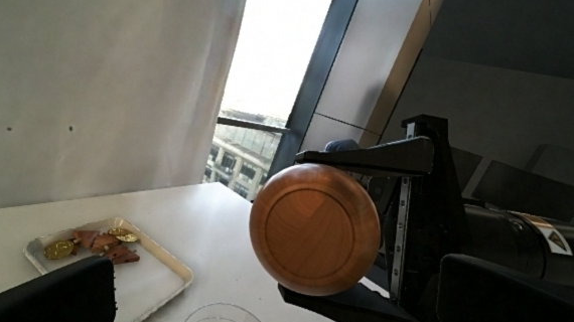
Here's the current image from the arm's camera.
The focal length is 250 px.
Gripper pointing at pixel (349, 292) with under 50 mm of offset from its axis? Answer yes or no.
No
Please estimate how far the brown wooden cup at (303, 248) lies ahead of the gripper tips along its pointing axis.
48 mm
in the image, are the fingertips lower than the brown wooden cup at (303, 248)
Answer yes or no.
Yes
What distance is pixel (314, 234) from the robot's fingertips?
54 mm
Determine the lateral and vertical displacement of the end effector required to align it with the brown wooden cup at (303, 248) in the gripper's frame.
18 mm right, 13 mm down
